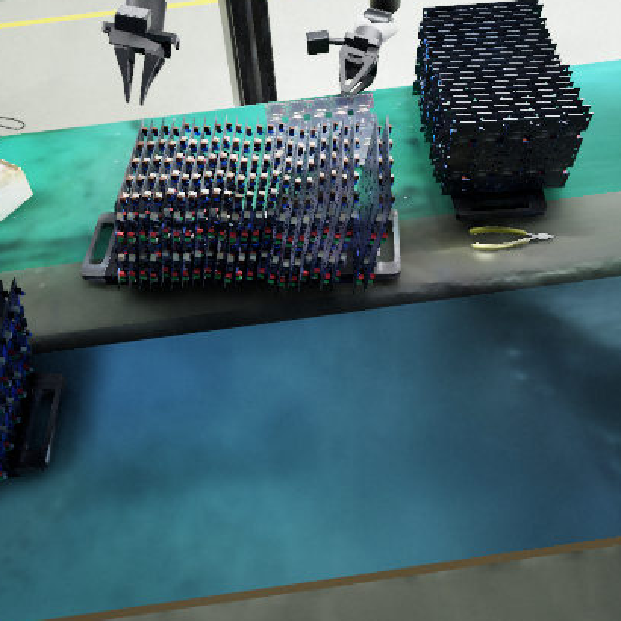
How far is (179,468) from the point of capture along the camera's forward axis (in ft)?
3.14

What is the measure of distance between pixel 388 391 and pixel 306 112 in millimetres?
609

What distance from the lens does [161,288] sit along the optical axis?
116.4 centimetres

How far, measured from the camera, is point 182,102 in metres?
2.77

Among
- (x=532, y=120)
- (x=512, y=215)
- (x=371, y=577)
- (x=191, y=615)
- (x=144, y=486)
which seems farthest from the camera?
(x=191, y=615)

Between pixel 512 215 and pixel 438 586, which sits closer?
pixel 512 215

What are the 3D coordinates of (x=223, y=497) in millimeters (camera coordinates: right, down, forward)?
(-106, 227, 927)

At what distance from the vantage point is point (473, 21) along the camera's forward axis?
1.29 meters

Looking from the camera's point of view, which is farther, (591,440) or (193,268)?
(193,268)

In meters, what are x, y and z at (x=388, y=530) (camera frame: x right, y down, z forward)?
(0.091, 0.256, 0.888)

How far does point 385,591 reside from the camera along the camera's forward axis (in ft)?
5.13

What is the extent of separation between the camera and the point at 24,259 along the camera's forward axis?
1223mm

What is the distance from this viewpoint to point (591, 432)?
95.8 cm

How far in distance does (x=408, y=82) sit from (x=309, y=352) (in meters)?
1.96

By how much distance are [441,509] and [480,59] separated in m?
0.70

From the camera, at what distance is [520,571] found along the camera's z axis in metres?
1.57

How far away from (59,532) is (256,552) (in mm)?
239

